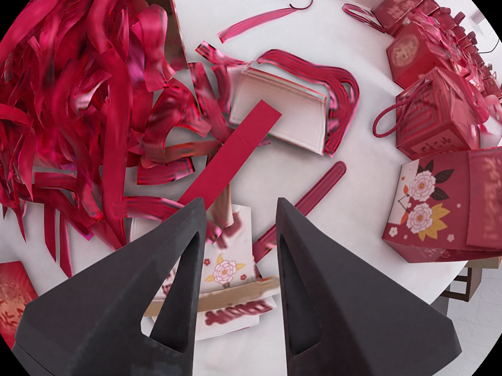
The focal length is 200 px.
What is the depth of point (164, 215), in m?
0.130
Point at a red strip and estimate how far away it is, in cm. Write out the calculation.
Pixel: (259, 125)
Edge pixels: (219, 150), (240, 167)
Size in pixels = sqrt((240 - 219)^2 + (167 - 150)^2) = 27 px
Real size: about 2.0 cm
Depth = focal length * real size / size in pixels = 200 * 2.0 / 27 = 14.8 cm
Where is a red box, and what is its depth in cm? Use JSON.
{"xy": [424, 50], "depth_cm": 15.3}
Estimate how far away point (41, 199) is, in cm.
11.5
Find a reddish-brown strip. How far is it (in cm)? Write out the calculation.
Pixel: (224, 216)
Edge pixels: (209, 206), (230, 204)
Size in pixels = sqrt((230 - 209)^2 + (206 - 204)^2) = 21 px
Real size: about 1.5 cm
Depth = focal length * real size / size in pixels = 200 * 1.5 / 21 = 14.3 cm
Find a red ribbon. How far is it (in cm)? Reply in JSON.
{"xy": [113, 160], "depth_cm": 11.8}
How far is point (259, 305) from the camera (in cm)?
13.2
